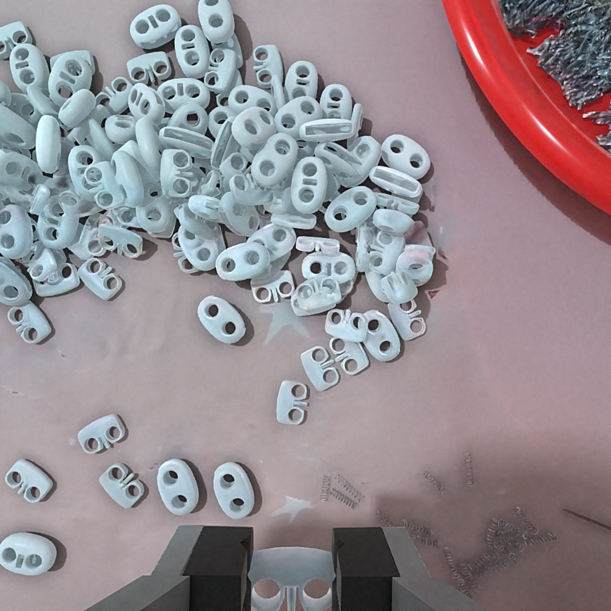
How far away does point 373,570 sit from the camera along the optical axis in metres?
0.064

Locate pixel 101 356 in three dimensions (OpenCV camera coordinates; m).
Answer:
(-0.087, 0.022, 0.165)

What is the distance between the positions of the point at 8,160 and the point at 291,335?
0.420ft

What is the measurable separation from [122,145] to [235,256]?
2.66 inches

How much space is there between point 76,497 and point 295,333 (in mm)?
114

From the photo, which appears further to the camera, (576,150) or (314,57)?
(314,57)

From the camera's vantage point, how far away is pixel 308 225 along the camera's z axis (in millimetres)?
154

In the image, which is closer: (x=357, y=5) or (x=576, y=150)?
(x=576, y=150)

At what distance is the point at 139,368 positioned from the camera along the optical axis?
165 mm

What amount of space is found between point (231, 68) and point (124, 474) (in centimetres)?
17.4

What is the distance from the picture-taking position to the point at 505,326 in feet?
0.540

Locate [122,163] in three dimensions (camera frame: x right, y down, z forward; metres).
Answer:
(-0.069, -0.054, 0.147)

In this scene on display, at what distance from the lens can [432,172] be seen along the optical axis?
6.60 inches

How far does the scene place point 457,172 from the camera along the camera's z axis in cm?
16.8

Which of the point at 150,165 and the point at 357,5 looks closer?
the point at 150,165

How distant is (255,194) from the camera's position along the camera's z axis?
0.151 metres

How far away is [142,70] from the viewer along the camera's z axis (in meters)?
0.169

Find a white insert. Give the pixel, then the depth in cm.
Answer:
(319, 562), 7.7 cm
